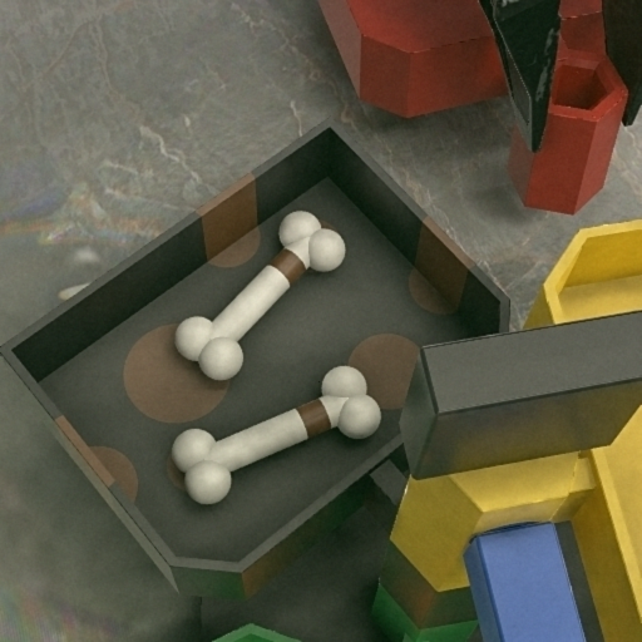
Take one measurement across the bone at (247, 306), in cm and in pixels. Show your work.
True size ≈ 5.9 cm
Edges: (197, 361), (320, 229)
Apparent size = √((320 - 197)² + (361 - 229)²) = 180 px
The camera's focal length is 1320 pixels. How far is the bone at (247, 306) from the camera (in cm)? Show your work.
Depth = focal length × true size / apparent size = 1320 × 5.9 / 180 = 43.3 cm
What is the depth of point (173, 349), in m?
0.422
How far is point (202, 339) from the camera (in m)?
0.410
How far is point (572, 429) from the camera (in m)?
0.263
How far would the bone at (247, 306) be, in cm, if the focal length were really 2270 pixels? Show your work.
Depth = focal length × true size / apparent size = 2270 × 5.9 / 180 = 74.4 cm
